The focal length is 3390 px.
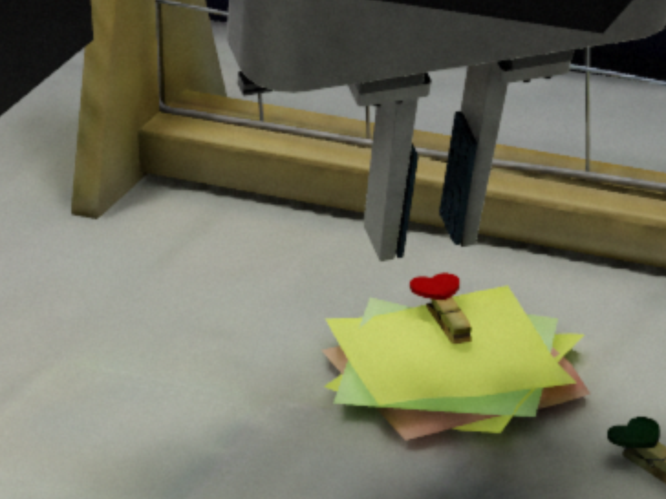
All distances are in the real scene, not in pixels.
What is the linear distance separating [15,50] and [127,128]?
0.749 metres

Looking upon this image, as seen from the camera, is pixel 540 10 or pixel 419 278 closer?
pixel 540 10

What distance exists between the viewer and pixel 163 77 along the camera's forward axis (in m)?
1.470

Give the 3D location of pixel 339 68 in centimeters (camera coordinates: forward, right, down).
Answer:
(114.5, 0.2, -6.1)

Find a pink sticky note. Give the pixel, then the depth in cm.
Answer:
(414, 428), 126.2 cm

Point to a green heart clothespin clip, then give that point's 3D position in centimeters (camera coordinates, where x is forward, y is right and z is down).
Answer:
(630,435), at (123.8, 10.9, 6.8)

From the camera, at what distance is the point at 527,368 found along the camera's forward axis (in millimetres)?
1290

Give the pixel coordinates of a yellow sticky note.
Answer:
[493, 359]

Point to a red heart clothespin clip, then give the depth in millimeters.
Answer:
(449, 286), 1324 millimeters

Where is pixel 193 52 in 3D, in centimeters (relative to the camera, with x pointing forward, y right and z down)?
(149.3, -6.2, -8.7)

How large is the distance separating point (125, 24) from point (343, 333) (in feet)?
0.628

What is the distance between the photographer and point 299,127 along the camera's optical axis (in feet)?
4.771

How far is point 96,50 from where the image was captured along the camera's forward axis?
1423 millimetres

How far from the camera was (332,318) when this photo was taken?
132.6 centimetres

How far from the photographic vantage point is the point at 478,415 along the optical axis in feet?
4.163

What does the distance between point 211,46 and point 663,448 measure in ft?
1.196

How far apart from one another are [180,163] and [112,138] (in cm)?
3.5

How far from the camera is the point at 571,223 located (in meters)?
1.381

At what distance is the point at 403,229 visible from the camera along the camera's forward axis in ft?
4.049
